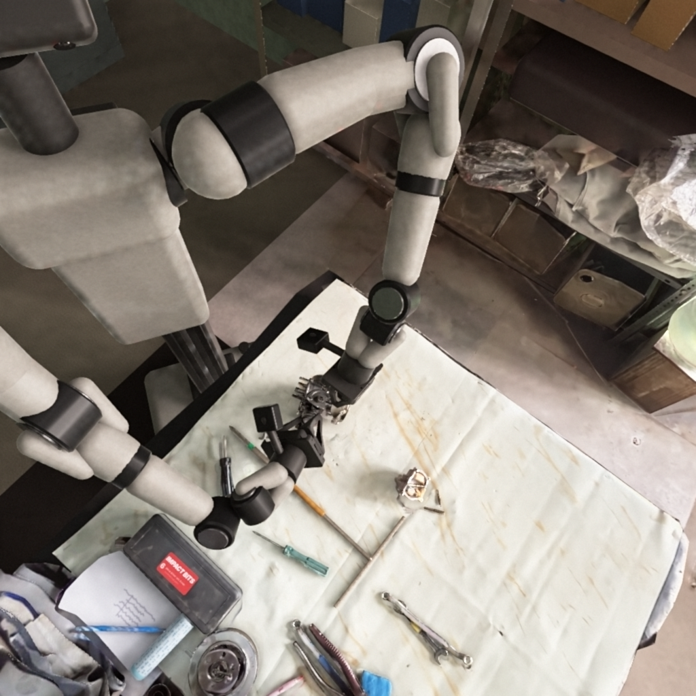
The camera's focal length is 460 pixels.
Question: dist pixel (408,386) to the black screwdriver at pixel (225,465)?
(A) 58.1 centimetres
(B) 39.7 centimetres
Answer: B

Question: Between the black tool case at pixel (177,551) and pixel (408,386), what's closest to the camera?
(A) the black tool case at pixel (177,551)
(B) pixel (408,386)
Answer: A

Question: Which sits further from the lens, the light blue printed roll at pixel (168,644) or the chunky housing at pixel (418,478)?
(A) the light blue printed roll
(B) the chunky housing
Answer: B

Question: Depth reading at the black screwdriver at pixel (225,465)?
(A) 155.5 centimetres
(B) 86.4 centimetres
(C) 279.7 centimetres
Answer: B

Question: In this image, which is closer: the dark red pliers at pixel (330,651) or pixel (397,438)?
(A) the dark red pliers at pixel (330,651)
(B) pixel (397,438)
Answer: A

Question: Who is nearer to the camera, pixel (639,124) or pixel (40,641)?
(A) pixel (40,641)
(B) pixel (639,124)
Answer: A

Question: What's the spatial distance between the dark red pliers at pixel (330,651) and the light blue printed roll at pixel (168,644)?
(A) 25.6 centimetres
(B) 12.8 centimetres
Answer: A

